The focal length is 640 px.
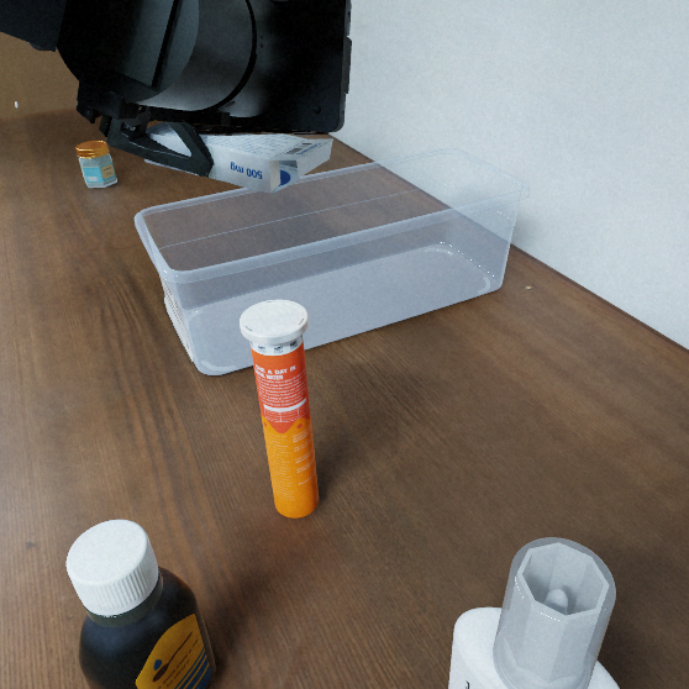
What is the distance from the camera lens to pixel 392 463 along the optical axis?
0.42 metres

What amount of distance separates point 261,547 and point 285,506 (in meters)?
0.03

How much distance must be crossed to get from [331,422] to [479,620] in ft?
0.80

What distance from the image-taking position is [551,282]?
0.60m

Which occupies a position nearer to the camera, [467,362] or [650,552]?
[650,552]

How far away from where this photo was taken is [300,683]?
0.31 metres

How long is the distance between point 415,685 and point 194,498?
177 millimetres

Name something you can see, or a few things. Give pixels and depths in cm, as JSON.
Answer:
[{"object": "orange tube", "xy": [292, 442], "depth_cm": 35.1}, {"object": "small container", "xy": [100, 171], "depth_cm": 83.5}, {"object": "black bottle", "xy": [140, 651], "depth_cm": 25.0}, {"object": "clear plastic container", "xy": [453, 232], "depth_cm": 52.4}]

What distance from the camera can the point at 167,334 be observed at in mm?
559

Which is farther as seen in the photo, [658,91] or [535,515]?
[658,91]

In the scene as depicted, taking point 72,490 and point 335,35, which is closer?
point 335,35

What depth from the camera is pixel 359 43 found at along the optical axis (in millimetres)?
836

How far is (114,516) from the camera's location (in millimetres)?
396

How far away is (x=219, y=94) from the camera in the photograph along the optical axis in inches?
10.10

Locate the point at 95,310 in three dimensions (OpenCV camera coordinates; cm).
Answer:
(-23.1, -3.1, 59.6)

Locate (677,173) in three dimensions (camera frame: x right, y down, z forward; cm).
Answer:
(25.0, -12.8, 47.3)

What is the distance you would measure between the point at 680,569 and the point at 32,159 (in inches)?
38.19

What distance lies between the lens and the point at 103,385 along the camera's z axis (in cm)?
50.3
